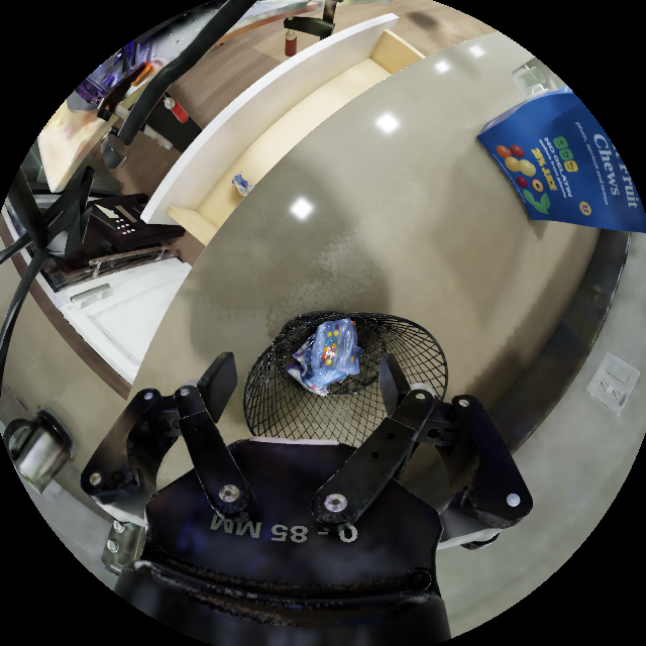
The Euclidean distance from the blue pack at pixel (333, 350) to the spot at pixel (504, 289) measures 30.3 centimetres.
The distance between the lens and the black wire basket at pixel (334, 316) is 17.5 centimetres.
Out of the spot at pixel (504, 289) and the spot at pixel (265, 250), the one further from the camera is the spot at pixel (504, 289).
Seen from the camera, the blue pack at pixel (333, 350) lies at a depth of 27.0 centimetres.
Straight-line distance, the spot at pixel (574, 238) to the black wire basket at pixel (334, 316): 61.5 centimetres.
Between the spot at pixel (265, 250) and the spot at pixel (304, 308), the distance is 8.2 centimetres.
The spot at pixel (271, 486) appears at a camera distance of 5.3 centimetres.
